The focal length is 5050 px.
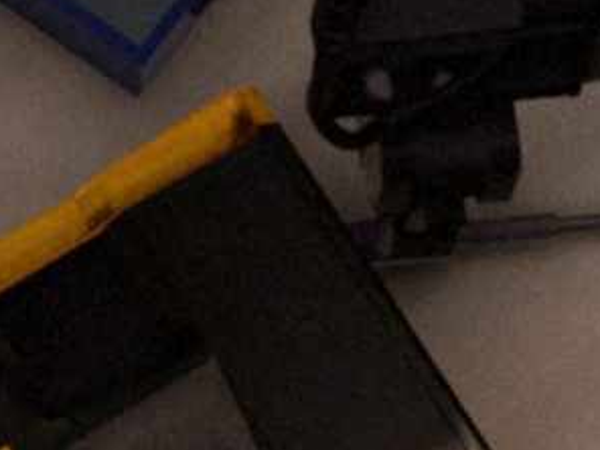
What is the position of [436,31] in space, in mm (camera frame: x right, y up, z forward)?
(48, 69, 1786)

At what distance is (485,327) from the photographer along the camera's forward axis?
2.063 m

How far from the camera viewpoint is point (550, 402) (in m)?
2.055

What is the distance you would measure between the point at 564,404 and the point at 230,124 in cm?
35.6

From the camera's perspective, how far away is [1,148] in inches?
81.50

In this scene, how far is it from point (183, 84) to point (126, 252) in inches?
14.32

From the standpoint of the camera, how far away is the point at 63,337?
5.661ft

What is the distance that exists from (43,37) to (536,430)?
0.261m

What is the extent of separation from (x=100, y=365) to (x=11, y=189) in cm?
35.0

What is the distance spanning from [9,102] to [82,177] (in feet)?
0.145

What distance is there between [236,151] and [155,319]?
0.213ft

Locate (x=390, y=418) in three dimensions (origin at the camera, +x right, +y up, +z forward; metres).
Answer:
(0.031, -0.066, 1.715)

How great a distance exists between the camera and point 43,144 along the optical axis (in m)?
2.072

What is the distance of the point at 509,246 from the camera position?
81.73 inches

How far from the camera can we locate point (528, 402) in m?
2.054

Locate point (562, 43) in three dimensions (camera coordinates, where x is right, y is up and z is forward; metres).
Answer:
(0.097, 0.067, 1.873)

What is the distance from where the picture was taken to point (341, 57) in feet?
5.851

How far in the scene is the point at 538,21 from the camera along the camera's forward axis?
5.907 feet
